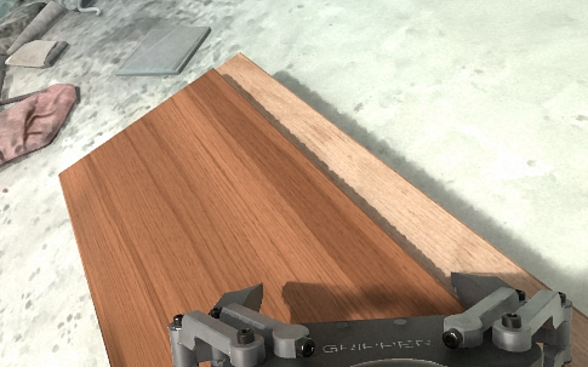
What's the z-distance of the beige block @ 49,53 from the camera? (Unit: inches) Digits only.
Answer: 29.7
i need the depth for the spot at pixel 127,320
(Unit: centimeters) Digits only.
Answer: 25.7
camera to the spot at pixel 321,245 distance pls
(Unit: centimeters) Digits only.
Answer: 23.8
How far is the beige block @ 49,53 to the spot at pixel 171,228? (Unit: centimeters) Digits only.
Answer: 63.7
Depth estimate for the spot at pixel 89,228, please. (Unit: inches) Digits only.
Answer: 12.9
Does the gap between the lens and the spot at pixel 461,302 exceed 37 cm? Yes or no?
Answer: No
